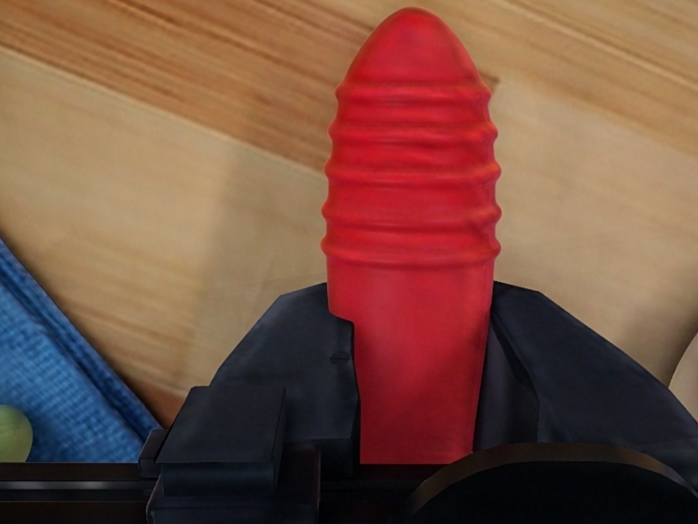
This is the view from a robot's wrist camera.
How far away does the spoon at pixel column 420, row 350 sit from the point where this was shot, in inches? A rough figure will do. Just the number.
4
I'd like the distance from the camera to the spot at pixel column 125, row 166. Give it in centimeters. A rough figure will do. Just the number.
14
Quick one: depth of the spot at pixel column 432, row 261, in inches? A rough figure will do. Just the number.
3
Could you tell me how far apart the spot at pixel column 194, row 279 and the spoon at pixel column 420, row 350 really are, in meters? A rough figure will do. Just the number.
0.07
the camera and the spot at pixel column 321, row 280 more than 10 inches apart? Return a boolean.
false
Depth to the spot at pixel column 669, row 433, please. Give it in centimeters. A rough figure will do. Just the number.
7
